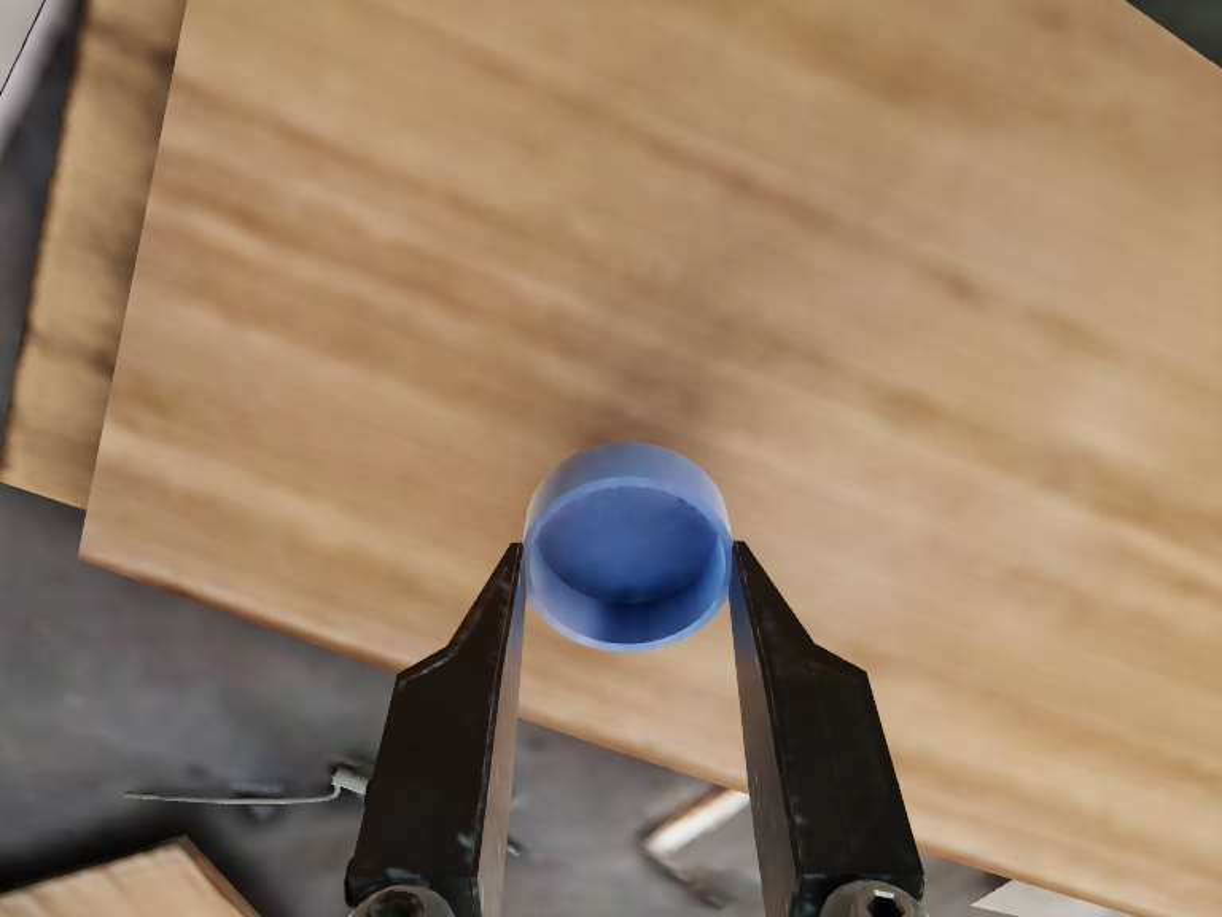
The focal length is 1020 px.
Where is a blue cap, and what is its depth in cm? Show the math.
Location: (607, 567)
Edge pixels: (521, 546), (733, 546)
Size in pixels = 733 − 521 = 212 px
True size ≈ 3.0 cm
Distance from the camera = focal length × true size ÷ size in pixels = 1020 × 3.0 ÷ 212 = 14.4 cm
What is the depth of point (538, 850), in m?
0.28
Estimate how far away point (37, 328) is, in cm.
18.7
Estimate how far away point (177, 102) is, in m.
0.15
